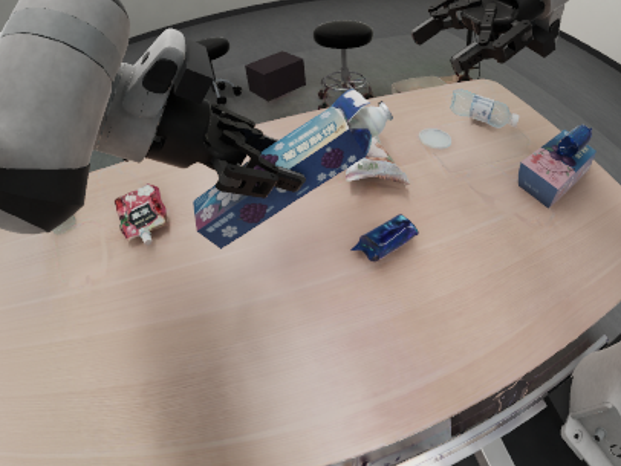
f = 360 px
Relative to the blue pack @ <377, 237>, the clear bottle @ <459, 98> is further back by 8.4 in.
Relative to the surface at <165, 89>, the blue box @ <323, 135> is further back by 4.7 in.
Relative to the surface at <340, 122>, the red jelly drink pouch @ <146, 207> is further back by 8.9 in.
Relative to the surface at <534, 156>, the stool @ <346, 31> is further back by 40.8 in.
Relative to the surface at <63, 181>, the surface at <227, 217> is further back by 9.3 in.
